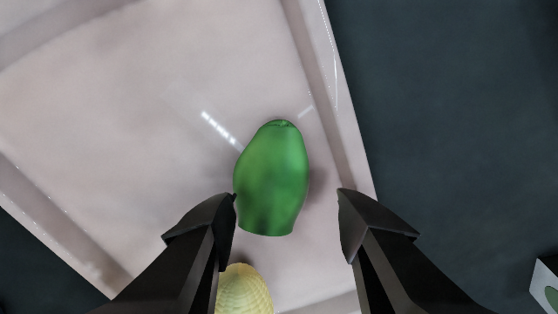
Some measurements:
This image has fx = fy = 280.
the green toy corn husk leaf z distance from camera: 0.121 metres.
the green toy corn husk leaf width (real): 0.034 metres.
